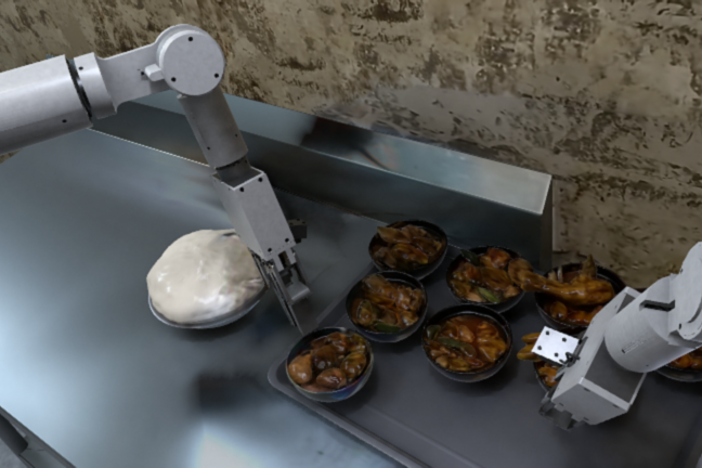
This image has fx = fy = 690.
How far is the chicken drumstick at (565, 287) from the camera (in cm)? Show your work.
True size ≈ 10.8 cm
Endpoints: (521, 284), (614, 291)
Size in the image = sqrt((614 - 521)^2 + (291 - 284)^2) = 93 px
Distance = focal length * true size / size in the image = 690 * 10.8 / 93 = 80.1 cm
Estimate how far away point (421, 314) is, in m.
0.863
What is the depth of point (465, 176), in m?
0.946
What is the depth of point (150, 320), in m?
1.041
